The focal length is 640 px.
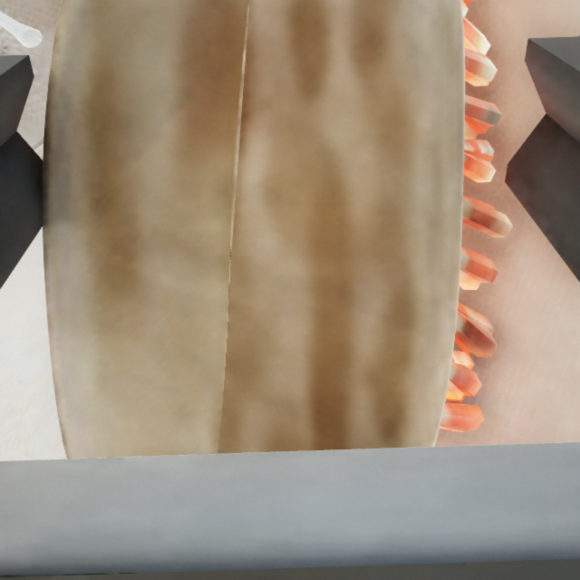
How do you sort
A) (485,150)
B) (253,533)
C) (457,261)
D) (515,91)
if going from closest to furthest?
(253,533)
(457,261)
(485,150)
(515,91)

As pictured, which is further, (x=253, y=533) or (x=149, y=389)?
(x=149, y=389)

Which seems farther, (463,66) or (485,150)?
(485,150)

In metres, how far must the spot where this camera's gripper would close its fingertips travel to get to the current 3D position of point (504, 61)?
0.057

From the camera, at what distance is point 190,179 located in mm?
92

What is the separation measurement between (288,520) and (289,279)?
0.220ft

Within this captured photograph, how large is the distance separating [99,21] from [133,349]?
4.6cm

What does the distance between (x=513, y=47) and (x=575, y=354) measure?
0.063 m

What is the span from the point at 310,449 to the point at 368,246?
0.029 meters

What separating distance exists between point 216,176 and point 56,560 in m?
0.074

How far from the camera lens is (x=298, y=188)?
90mm

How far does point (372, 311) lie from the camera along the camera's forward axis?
87mm

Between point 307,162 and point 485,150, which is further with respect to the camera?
point 485,150

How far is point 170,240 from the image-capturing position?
0.092 meters

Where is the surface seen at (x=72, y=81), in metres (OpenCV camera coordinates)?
(-0.030, -0.029, 0.090)

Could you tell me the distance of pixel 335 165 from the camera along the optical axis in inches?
3.50

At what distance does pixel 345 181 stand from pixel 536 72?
1.18 inches

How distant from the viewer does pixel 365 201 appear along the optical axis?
0.288ft

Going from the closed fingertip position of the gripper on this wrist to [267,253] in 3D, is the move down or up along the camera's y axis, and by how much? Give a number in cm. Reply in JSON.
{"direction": "down", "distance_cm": 2.5}

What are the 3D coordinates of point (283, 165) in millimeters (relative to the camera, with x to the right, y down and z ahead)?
(-1, -17, 90)

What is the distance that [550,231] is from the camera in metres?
0.084

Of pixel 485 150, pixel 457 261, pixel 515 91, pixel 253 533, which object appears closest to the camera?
pixel 253 533

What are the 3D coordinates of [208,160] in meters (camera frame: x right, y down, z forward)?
(-0.012, -0.018, 0.092)

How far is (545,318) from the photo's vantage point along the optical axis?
0.127 m

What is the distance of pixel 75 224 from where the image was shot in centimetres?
9.2

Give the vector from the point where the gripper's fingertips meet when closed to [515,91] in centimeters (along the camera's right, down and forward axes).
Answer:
(4.8, -1.0, 2.8)

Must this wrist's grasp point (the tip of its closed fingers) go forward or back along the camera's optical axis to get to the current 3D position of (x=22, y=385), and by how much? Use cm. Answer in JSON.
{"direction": "forward", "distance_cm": 5.8}
